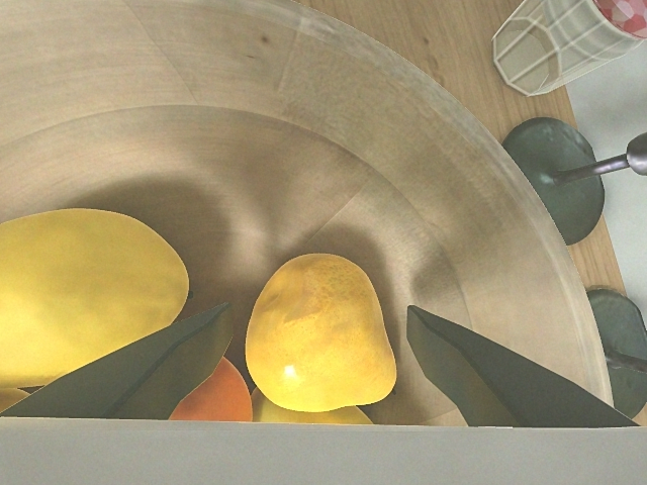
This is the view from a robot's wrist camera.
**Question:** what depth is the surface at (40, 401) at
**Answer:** Somewhere near 6.8 centimetres.

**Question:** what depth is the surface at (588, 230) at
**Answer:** Somewhere near 27.9 centimetres.

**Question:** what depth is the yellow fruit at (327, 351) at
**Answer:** Somewhere near 12.2 centimetres.

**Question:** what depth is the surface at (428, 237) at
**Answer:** Somewhere near 16.1 centimetres.

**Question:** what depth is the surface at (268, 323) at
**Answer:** Somewhere near 13.3 centimetres.

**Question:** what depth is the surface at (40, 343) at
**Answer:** Somewhere near 10.0 centimetres.

